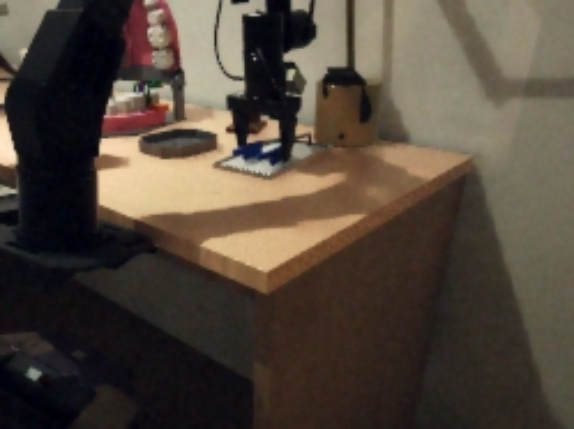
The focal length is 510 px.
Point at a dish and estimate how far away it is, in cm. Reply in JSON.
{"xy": [153, 148], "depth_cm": 82.4}
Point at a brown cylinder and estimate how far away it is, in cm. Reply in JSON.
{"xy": [337, 116], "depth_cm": 87.6}
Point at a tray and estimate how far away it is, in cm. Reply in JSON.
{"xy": [300, 151], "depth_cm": 85.9}
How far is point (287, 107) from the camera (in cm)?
71.5
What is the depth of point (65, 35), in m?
0.472
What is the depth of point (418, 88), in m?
0.885
